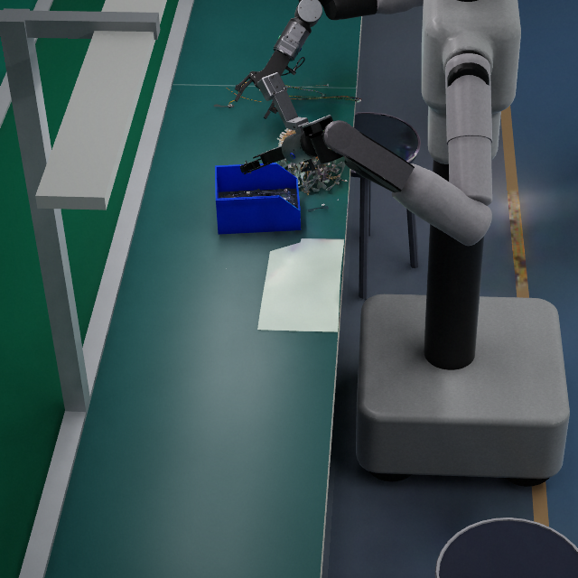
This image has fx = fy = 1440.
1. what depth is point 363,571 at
343 centimetres
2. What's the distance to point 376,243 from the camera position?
441 centimetres
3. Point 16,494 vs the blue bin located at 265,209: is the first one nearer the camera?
yes
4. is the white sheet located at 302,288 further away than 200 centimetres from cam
yes
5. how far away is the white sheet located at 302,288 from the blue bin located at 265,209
22 centimetres
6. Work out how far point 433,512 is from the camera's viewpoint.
357 centimetres
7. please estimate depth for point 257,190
318 centimetres
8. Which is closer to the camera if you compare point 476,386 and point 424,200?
point 424,200
